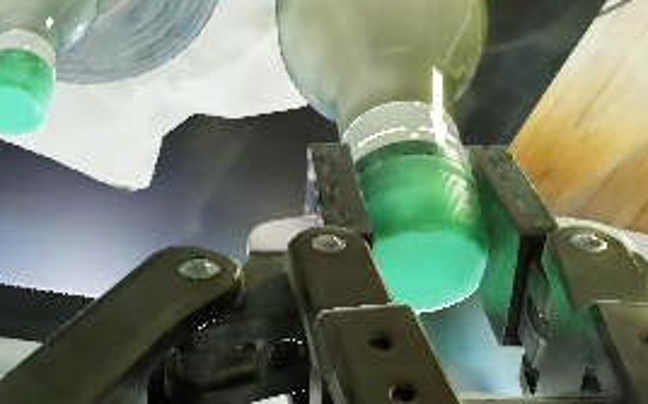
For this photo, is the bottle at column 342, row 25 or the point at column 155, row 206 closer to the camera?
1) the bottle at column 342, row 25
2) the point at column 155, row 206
1)
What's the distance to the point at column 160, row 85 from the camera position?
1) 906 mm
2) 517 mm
2)
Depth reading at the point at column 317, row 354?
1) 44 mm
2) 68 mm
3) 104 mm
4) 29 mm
3)
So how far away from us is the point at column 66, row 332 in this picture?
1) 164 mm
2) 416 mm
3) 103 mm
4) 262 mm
3)
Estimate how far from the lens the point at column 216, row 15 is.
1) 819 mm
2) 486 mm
2)
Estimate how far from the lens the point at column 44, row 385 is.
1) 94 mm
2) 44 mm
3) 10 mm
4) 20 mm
1)
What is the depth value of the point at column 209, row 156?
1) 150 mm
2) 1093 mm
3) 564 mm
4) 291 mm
3)
